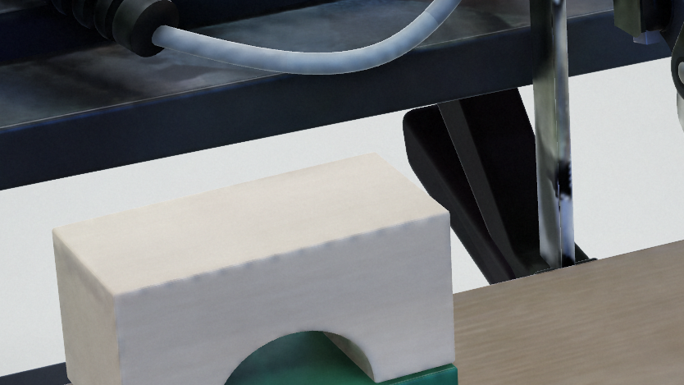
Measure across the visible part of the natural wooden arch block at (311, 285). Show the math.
Physical span: about 6.7 cm
Endpoints: (64, 345), (450, 252)
Apparent span = sqrt((450 - 64)^2 + (345 - 252)^2) = 397 px
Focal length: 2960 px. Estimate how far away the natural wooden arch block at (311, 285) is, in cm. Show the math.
Depth = focal length * physical span / apparent span = 2960 * 6.7 / 397 = 50.0 cm
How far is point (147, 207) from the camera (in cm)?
50.4
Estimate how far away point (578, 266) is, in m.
0.674
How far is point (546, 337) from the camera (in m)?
0.644
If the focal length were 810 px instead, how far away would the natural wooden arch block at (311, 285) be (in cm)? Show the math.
Depth = focal length * physical span / apparent span = 810 * 6.7 / 397 = 13.7 cm
